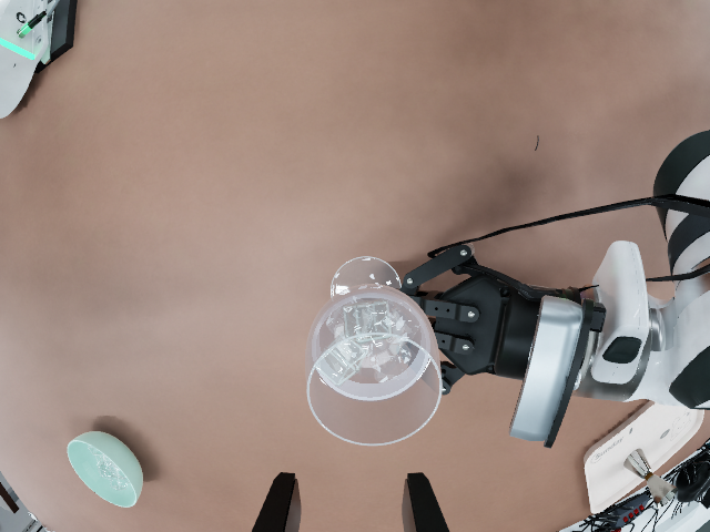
How far does the clear wine glass at <402, 362> sit to either side of the jaws, in centimeters? Roughly is fine. right: 3
For a straight-on approach to pixel <530, 258>, what lateral and vertical repositioning does the gripper need first, in centimeters? Roughly is fine. right: 19, up: 5
For the fingers to point straight at pixel <693, 263>, how much horizontal and vertical travel is needed, in centimeters? Roughly is fine. right: 20, up: 8
Measured only along the gripper's pointing direction, how far away from the fingertips is the clear wine glass at <402, 362>, in centimeters? Roughly is fine. Leave out the unit. 10
Determine the displacement, expressed in the gripper frame, that brings the fingertips to pixel <693, 321>. Give it in centimeters. Roughly is fine. right: 19, up: 5, forward: 2
